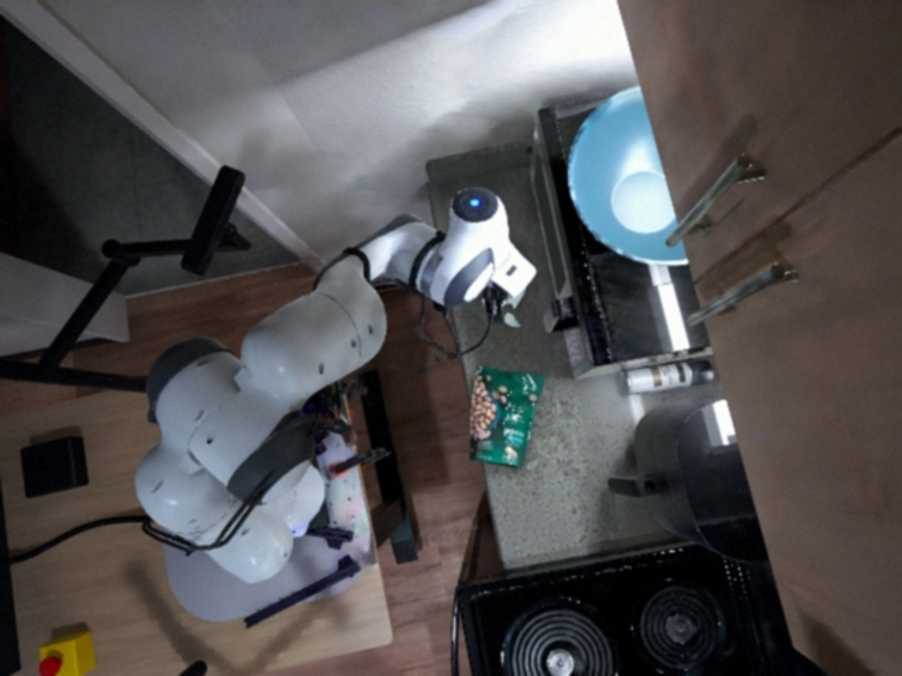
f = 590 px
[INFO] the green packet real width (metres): 0.13
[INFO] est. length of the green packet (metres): 0.20
